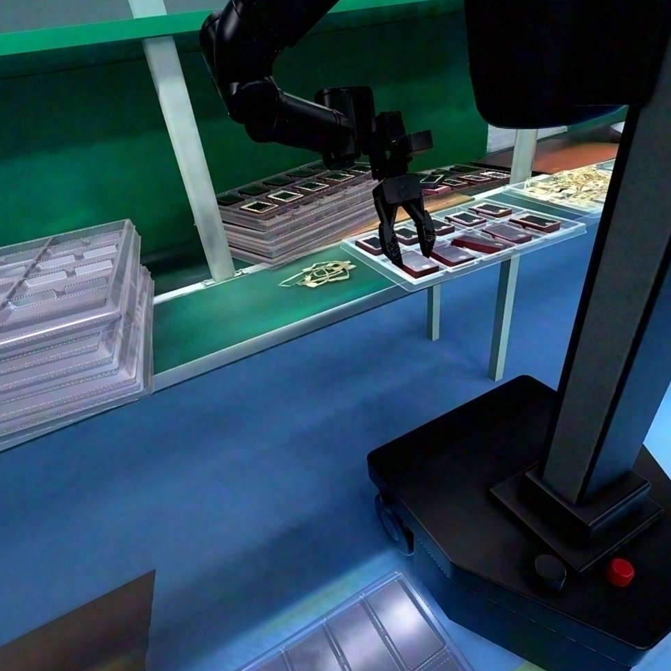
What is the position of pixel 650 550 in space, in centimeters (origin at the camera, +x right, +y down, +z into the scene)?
(59.7, 41.2, 78.5)

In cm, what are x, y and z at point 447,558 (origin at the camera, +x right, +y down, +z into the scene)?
(22.4, 45.1, 81.1)

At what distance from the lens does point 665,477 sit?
914mm

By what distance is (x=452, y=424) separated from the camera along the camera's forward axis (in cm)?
111.2

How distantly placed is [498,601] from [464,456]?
31.7 cm

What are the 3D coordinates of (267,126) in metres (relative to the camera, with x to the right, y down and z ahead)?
(-0.107, -0.320, 0.644)

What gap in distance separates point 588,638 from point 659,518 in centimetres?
29.4

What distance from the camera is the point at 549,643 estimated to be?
30.73 inches

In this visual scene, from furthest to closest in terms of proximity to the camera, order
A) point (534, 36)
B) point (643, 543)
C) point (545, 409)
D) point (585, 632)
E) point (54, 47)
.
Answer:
point (545, 409), point (643, 543), point (585, 632), point (54, 47), point (534, 36)

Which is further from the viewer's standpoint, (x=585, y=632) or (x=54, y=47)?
(x=585, y=632)

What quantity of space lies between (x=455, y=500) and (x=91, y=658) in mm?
990

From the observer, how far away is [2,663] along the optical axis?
3.181ft

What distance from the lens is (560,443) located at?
0.740 m

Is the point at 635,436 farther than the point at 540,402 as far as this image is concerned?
No

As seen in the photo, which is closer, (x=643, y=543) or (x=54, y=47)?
(x=54, y=47)

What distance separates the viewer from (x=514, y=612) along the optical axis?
78.6 cm

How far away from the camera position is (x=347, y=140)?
76.4 cm

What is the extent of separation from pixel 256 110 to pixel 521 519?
0.882 meters

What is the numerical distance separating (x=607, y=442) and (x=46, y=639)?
1403 mm

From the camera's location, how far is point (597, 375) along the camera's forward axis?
24.83 inches

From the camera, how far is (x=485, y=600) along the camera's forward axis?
2.675 ft

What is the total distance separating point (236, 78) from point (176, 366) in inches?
16.85

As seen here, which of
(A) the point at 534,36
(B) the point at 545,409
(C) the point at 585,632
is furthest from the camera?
(B) the point at 545,409
